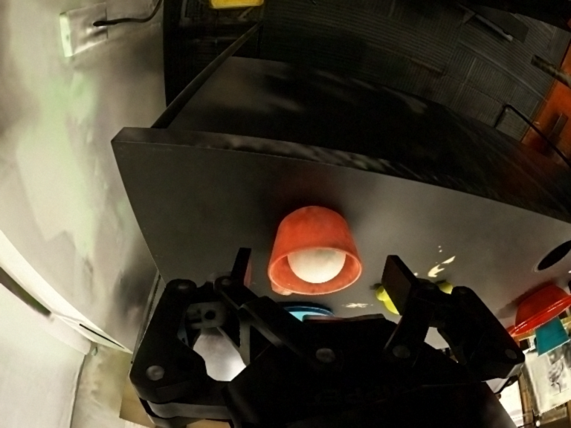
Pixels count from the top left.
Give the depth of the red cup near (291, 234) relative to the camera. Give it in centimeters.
15
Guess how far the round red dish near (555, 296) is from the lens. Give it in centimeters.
28
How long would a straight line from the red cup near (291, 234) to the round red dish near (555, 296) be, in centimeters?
53
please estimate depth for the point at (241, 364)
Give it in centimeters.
34
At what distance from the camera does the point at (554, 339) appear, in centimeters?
32
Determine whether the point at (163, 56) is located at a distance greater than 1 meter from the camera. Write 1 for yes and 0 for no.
0
